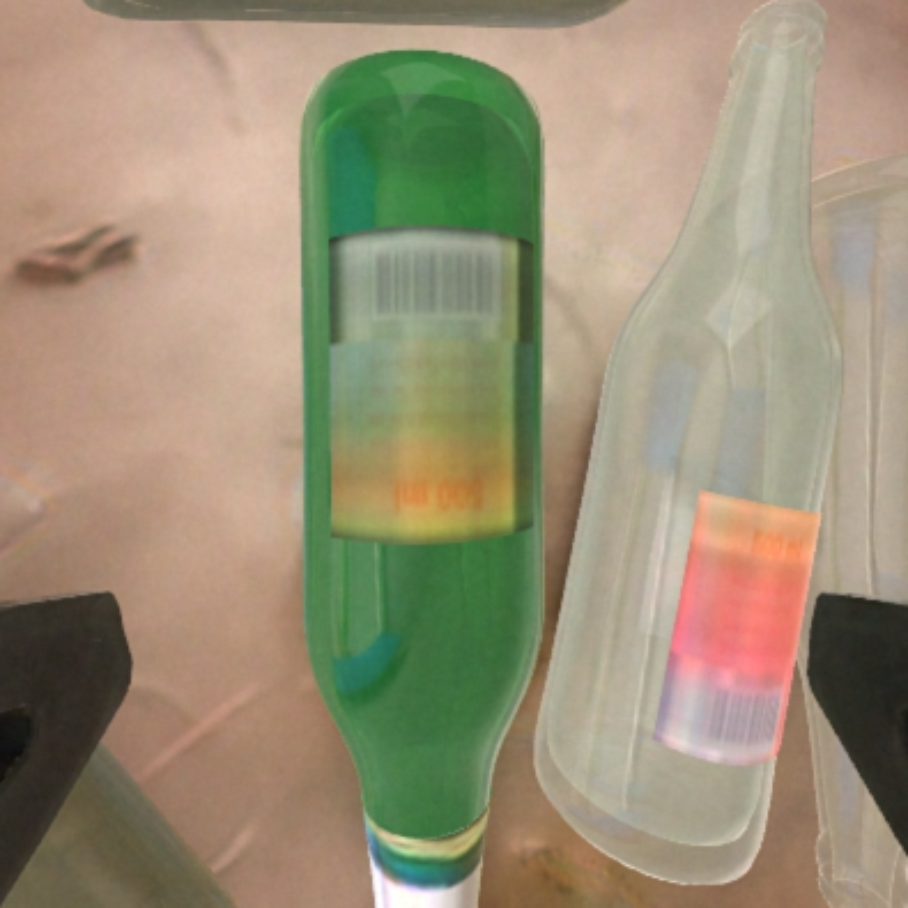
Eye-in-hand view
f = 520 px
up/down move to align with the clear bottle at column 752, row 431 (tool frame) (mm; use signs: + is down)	-14
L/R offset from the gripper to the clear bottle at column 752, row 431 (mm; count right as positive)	+78
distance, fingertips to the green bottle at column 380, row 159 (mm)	104
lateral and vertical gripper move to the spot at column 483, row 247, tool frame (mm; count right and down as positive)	[+4, -60]
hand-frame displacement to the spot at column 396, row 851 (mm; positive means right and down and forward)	[-19, +98, +60]
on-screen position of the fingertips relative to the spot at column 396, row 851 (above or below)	above
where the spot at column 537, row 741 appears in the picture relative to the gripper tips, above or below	below
